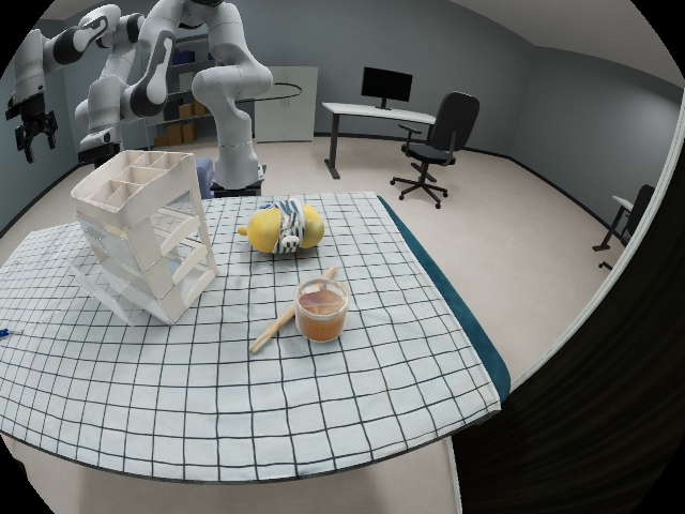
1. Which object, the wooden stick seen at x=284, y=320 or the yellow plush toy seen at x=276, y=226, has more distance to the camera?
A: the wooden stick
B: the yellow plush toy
B
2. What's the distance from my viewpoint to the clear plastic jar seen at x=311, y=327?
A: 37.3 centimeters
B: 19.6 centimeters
A
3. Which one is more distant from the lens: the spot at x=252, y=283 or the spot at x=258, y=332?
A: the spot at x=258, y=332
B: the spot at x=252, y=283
B
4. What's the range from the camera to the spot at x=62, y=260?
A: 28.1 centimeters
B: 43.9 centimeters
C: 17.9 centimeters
B
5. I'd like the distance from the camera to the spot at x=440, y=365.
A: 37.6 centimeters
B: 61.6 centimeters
A
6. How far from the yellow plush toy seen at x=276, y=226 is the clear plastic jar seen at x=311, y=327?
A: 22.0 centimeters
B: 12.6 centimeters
A
